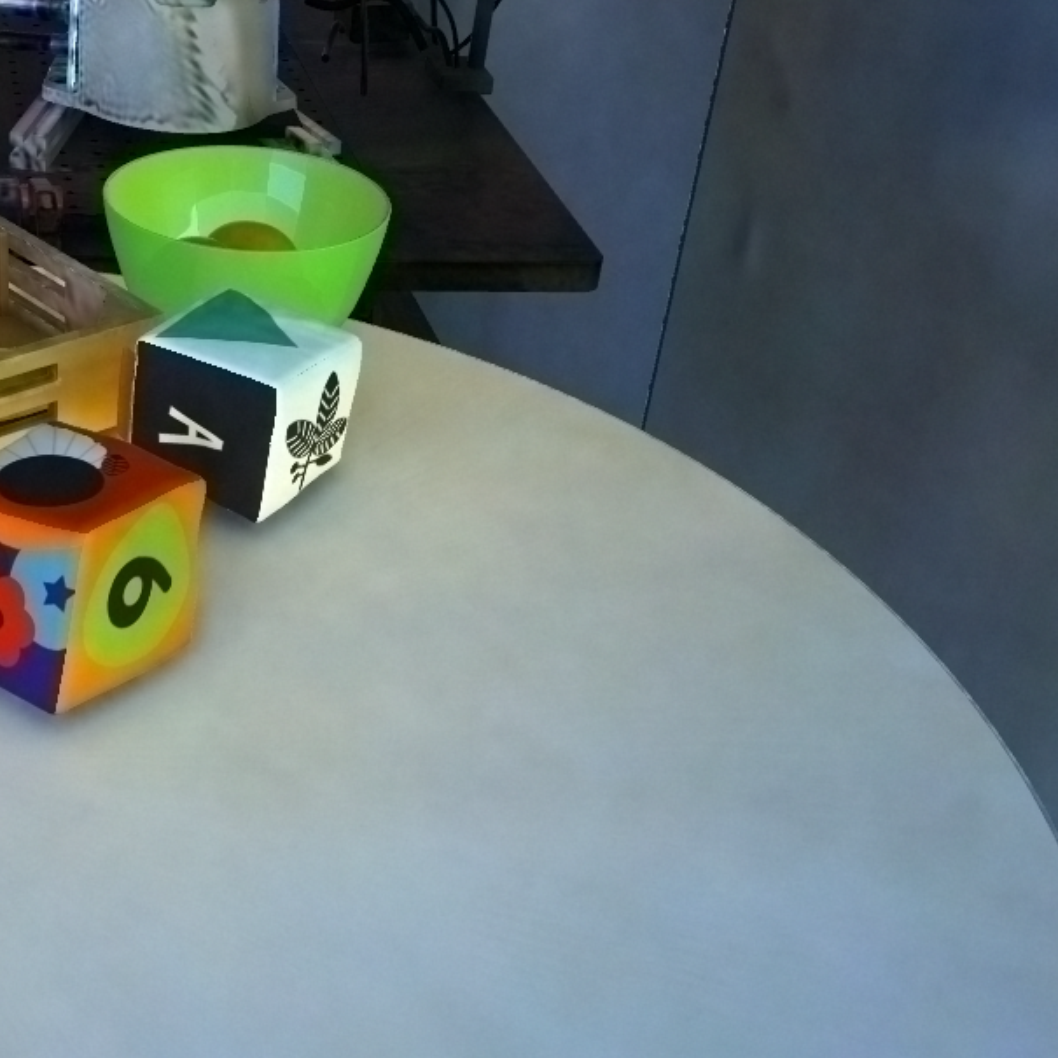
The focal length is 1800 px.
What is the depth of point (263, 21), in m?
1.280
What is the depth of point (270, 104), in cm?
131.3
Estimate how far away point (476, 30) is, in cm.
152.0
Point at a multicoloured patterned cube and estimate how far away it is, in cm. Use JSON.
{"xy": [74, 535], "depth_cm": 65.6}
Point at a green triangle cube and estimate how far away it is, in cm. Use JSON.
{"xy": [231, 417], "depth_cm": 79.6}
